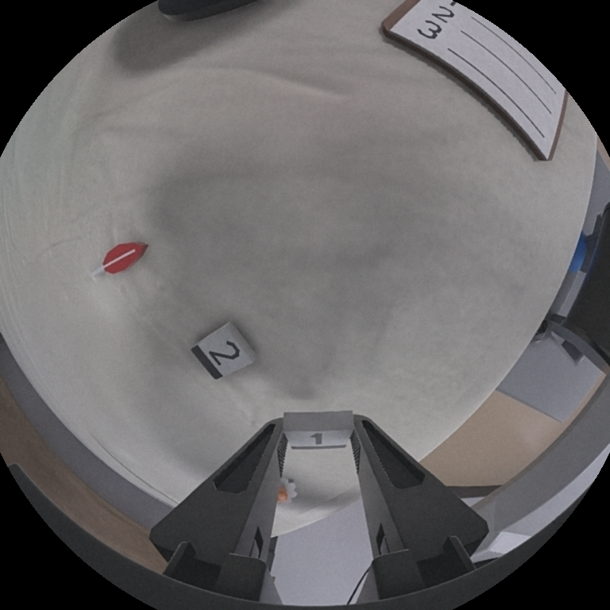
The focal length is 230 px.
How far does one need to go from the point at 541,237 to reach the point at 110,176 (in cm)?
28.8

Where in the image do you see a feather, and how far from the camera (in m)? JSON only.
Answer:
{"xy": [132, 252], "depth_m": 0.116}

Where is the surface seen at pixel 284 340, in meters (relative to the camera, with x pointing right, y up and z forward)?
(-0.011, -0.020, 0.131)

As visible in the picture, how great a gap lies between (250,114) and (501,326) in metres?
0.189

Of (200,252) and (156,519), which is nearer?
(200,252)

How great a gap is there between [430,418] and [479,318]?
82mm

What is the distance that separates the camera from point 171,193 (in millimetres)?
108

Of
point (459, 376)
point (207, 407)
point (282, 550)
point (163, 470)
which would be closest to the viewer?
point (459, 376)

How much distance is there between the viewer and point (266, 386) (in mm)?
146

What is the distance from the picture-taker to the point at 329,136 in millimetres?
90

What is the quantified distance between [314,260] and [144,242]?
0.108 metres

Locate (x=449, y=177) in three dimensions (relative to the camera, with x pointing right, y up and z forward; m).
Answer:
(0.071, 0.063, 0.088)

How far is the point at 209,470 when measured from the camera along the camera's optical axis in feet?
0.696

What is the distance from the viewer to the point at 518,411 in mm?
614

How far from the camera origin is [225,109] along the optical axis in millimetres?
88

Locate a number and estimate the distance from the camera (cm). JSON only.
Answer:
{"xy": [301, 428], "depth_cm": 7.6}

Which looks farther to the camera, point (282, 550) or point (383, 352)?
point (282, 550)

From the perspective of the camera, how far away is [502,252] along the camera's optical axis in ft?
0.314

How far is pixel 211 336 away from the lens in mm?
127
